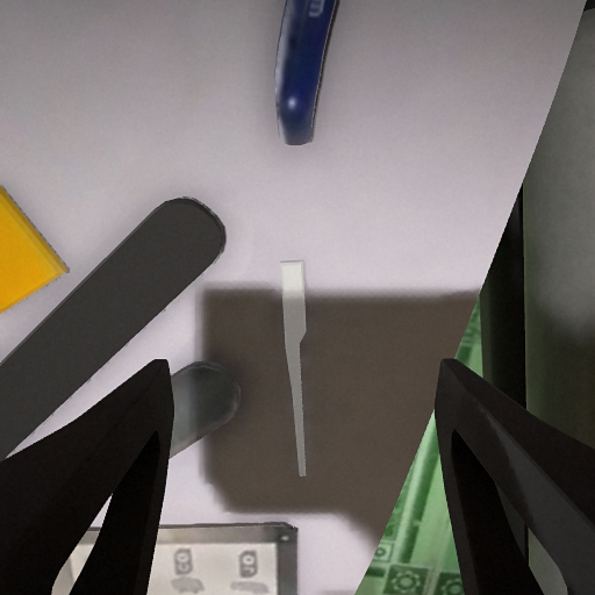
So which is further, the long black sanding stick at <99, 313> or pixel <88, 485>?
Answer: the long black sanding stick at <99, 313>
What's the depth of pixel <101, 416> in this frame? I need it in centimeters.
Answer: 9.9 centimeters
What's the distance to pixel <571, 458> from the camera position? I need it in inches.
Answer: 3.3 inches
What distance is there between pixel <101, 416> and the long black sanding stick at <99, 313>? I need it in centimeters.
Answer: 8.5 centimeters
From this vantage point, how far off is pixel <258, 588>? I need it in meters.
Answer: 0.223 meters
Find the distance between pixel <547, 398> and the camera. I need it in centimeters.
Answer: 36.2 centimeters
